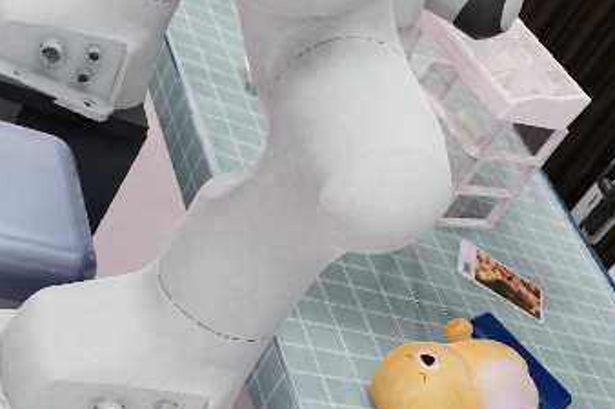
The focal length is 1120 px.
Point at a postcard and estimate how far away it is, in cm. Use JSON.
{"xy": [508, 280], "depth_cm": 154.2}
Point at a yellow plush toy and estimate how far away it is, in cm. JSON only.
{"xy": [475, 386], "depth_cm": 114.9}
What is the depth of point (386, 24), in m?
0.782
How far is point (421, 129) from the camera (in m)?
0.721
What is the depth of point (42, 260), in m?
1.009
